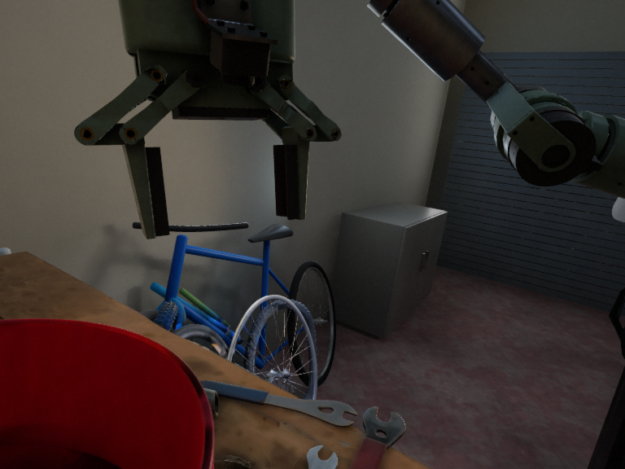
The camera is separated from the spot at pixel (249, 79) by 0.191 meters.
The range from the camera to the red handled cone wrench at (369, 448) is 0.383 meters.
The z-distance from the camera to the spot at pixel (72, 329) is 0.208 meters.
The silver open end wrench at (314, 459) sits 0.361 meters from the camera.
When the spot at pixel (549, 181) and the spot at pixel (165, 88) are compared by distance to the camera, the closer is the spot at pixel (165, 88).
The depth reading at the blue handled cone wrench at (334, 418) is 0.424 meters.
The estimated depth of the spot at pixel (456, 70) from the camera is 0.502 meters.
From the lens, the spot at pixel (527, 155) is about 0.448 meters away.
